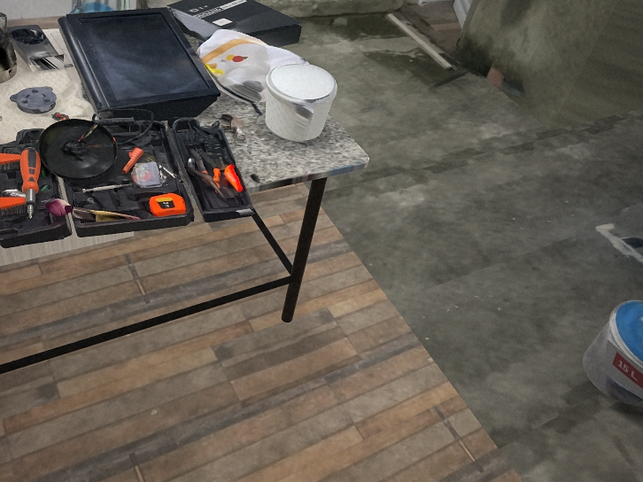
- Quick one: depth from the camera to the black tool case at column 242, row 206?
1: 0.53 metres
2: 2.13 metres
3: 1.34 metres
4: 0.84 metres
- 3: 1.34 metres
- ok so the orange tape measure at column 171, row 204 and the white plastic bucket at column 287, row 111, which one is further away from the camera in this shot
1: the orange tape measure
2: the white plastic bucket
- 2: the white plastic bucket
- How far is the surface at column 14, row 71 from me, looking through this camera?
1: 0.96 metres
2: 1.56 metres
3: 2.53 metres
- 2: 1.56 metres
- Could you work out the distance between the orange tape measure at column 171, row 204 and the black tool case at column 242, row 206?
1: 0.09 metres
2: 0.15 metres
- 2: 0.15 metres
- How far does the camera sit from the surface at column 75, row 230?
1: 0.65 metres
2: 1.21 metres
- 2: 1.21 metres
